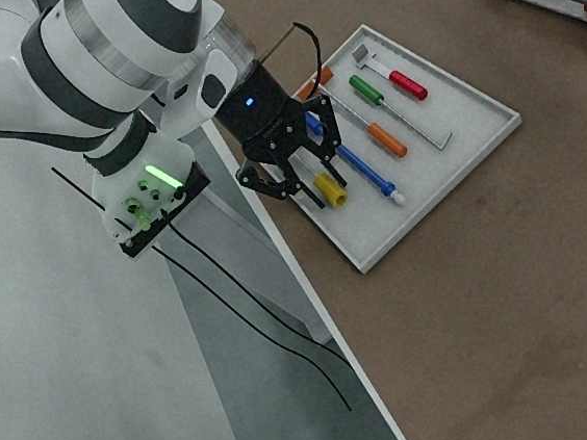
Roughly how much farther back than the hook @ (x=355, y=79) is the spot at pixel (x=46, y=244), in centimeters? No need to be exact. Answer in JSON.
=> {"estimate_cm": 67}
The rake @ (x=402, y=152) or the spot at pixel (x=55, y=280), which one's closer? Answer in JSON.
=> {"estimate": "rake @ (x=402, y=152)"}
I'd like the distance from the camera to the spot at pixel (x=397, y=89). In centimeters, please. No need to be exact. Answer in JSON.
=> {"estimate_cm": 71}
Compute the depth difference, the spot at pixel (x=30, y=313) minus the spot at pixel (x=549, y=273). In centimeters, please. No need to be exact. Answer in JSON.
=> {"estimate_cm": 66}
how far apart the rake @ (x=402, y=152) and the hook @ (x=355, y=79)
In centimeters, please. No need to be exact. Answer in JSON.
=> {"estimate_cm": 14}
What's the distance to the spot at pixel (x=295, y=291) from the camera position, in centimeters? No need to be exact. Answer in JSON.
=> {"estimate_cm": 137}
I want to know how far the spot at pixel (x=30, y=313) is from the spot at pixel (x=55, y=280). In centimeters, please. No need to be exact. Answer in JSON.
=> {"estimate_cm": 17}
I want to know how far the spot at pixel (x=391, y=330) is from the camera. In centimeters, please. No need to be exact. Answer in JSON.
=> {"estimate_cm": 56}
